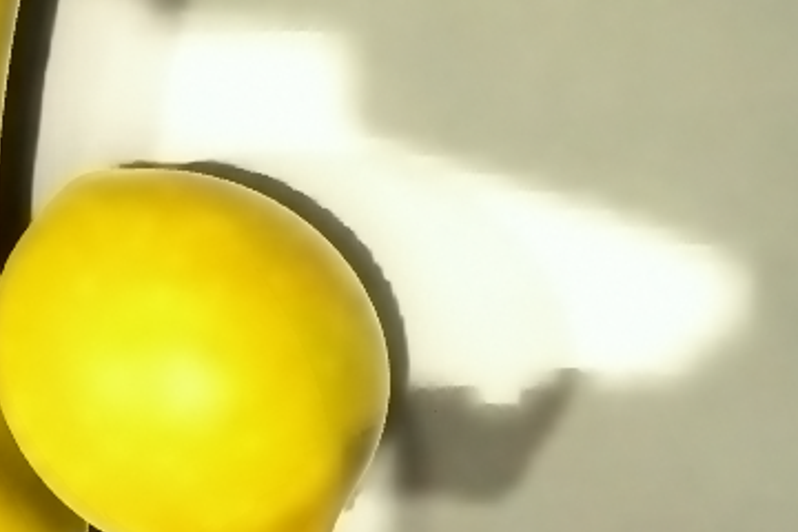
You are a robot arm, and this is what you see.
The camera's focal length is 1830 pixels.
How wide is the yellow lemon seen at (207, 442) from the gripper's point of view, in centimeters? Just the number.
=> 5.8
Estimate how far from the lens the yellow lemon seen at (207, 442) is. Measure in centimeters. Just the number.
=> 25.1
